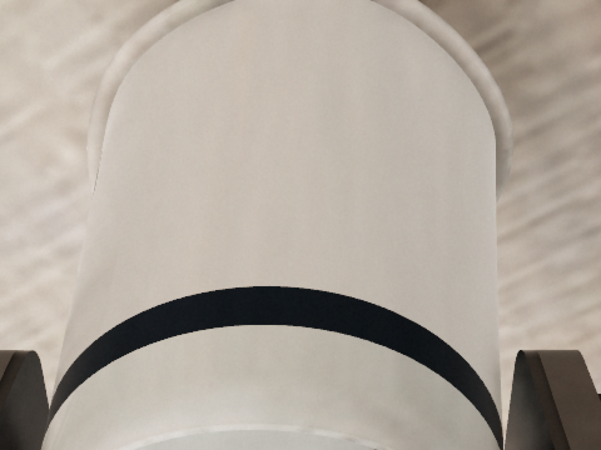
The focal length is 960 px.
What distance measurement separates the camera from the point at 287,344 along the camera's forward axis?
92 millimetres

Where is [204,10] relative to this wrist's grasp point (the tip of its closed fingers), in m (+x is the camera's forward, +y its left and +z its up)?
(0.029, 0.012, 0.057)

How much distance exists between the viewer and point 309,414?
0.284 ft

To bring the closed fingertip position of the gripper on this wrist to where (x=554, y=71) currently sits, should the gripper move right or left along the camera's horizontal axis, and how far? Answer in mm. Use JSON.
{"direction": "right", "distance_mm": 56}

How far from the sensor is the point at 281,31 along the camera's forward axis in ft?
0.446

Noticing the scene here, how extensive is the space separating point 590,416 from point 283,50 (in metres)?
0.063

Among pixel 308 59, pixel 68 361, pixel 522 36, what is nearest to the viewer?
pixel 68 361

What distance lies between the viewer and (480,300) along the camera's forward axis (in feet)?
0.379

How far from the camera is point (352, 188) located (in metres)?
0.112

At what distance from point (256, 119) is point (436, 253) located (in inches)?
1.12

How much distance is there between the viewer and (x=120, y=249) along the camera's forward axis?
0.371 ft

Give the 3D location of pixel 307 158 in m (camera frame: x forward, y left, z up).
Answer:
(0.114, -0.001, 0.008)

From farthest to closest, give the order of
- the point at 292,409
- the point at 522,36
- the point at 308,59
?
the point at 522,36, the point at 308,59, the point at 292,409

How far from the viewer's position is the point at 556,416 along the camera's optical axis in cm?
10.2

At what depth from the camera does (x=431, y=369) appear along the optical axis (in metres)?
0.097

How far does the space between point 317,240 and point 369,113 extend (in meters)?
0.027

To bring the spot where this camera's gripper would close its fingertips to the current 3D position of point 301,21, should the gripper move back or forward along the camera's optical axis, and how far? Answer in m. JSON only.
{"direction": "forward", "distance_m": 0.019}

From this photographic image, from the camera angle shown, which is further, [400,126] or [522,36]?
[522,36]

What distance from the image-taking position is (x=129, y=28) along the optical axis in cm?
20.0

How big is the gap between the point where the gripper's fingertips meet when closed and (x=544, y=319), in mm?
140

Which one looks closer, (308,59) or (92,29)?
(308,59)

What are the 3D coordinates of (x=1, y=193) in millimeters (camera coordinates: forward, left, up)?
(226, 69, 7)

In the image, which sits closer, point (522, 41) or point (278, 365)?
point (278, 365)

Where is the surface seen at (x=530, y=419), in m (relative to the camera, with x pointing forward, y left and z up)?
(0.109, -0.026, -0.022)

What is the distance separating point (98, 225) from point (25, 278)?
0.407 feet
